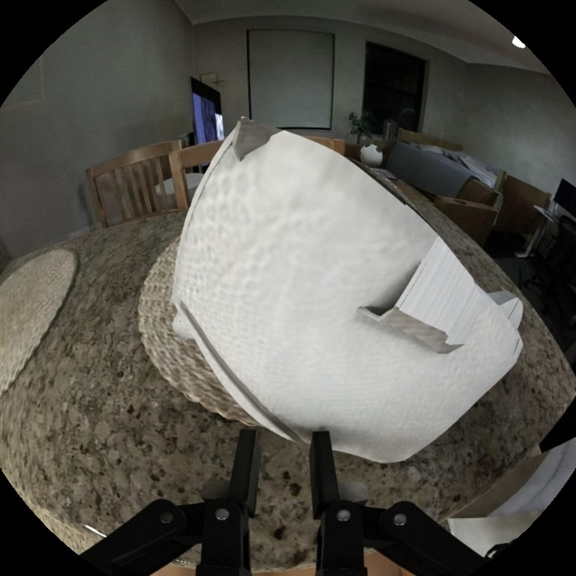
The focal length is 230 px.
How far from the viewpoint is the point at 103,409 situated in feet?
0.461

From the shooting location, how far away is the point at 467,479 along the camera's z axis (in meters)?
0.098

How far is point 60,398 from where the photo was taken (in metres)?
0.136

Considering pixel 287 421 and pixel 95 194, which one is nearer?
pixel 287 421

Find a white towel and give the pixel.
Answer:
[328, 239]

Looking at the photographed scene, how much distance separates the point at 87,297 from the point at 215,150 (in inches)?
18.94

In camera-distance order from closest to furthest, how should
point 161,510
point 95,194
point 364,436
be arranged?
point 161,510 < point 364,436 < point 95,194

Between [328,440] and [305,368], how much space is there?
1.47 inches

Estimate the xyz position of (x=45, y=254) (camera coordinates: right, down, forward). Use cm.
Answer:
(-55.2, -7.6, 32.2)

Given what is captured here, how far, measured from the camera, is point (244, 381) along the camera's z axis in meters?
0.099

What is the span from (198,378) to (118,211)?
4.365ft

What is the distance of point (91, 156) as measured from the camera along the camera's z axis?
2.340 ft

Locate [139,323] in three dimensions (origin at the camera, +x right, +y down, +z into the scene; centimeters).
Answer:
(-15.3, 3.7, 20.6)

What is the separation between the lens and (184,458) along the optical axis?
4.93 inches

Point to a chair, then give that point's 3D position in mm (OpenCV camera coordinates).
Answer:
(206, 154), at (-215, -352, 524)

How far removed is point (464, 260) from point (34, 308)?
0.686 meters

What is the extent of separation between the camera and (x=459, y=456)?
114 millimetres

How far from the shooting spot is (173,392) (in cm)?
16.3

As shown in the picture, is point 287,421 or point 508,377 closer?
point 287,421
